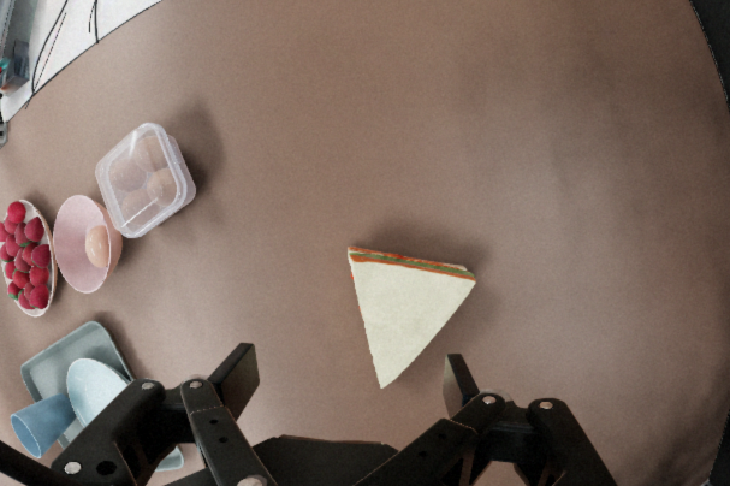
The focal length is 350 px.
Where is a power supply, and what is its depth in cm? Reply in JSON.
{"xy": [25, 78], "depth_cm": 31.6}
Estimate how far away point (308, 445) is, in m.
0.082
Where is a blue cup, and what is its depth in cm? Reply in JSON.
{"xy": [54, 413], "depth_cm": 34.0}
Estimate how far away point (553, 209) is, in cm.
34.3
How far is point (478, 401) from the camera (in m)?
0.102
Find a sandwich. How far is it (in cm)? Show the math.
Pixel: (405, 296)
Edges: (363, 318), (470, 291)
Size in the image = √((470 - 363)² + (318 - 291)²) = 110 px
Real size ≈ 10.1 cm
Depth = focal length × real size / size in the image = 350 × 10.1 / 110 = 32.1 cm
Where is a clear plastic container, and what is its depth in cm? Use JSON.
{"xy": [131, 202], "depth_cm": 28.0}
